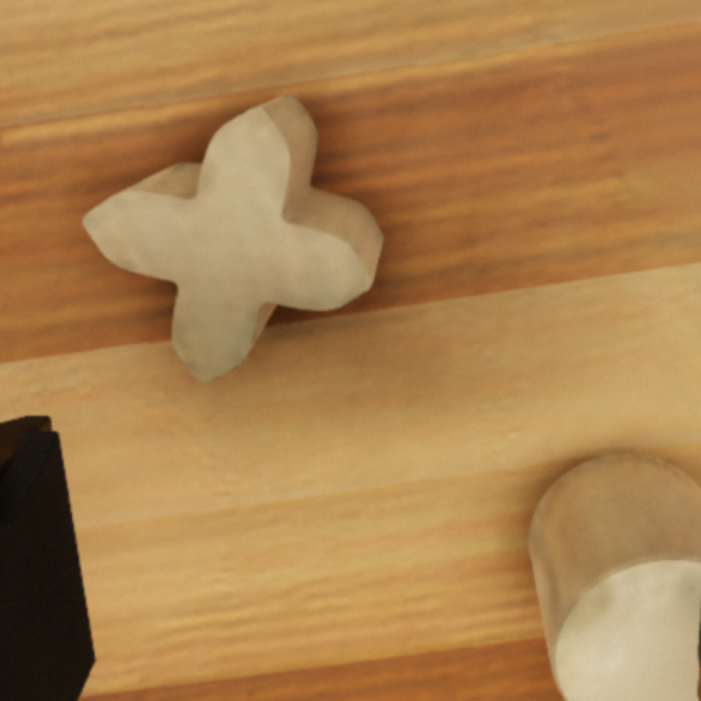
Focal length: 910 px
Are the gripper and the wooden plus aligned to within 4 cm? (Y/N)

Y

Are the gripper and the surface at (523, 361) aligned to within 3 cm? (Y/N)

Y

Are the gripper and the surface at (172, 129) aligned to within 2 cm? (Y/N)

N

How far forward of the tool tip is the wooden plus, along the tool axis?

3.5 cm forward.

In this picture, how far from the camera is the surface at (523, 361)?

Estimated at 13.5 cm.

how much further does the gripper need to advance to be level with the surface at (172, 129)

6.0 cm forward.

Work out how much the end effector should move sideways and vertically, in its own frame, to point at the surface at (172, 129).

It's 3.2 cm left and 2.8 cm up in the gripper's frame.

